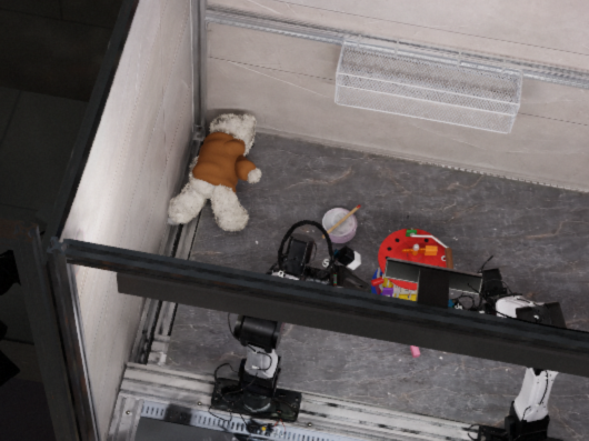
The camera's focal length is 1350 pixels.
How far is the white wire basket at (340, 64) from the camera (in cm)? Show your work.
Real size: about 45.1 cm
Edge pixels: (336, 72), (521, 102)
Apparent size = sqrt((521 - 336)^2 + (102 - 72)^2) = 187 px
Depth = focal length * real size / apparent size = 1350 * 45.1 / 187 = 325.6 cm
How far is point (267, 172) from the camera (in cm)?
345.3
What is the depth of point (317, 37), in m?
3.177
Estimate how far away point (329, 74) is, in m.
3.337
